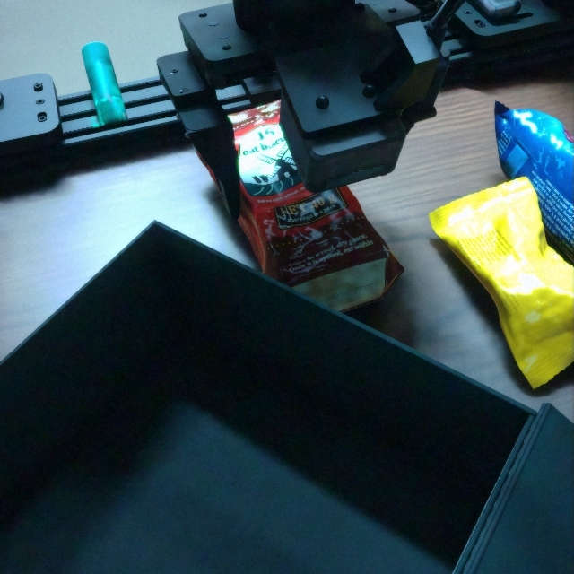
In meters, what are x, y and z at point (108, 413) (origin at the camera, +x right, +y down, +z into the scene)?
(-0.087, 0.062, 0.318)

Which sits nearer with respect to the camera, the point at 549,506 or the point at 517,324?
the point at 549,506

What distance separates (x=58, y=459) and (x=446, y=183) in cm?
28.4

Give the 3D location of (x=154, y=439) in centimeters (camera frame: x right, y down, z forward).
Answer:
(-6.3, 7.2, 30.8)

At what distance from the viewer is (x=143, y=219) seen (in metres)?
0.41

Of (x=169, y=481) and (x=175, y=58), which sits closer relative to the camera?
(x=169, y=481)

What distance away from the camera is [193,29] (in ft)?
1.00

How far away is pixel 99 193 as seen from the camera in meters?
0.43

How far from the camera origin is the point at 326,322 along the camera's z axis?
26.5 centimetres

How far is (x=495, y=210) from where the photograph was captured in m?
0.38

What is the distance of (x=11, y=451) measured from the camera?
273 mm

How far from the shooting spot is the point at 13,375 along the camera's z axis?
0.26m

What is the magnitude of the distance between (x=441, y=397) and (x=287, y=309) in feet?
0.24

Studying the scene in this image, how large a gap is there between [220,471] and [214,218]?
170 mm

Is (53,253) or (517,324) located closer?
(517,324)

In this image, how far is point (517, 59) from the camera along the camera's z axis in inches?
19.74

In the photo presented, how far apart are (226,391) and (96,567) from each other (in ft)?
0.32

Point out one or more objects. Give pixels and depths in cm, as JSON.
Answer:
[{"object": "yellow snack wrapper", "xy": [494, 237], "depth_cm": 36.3}]
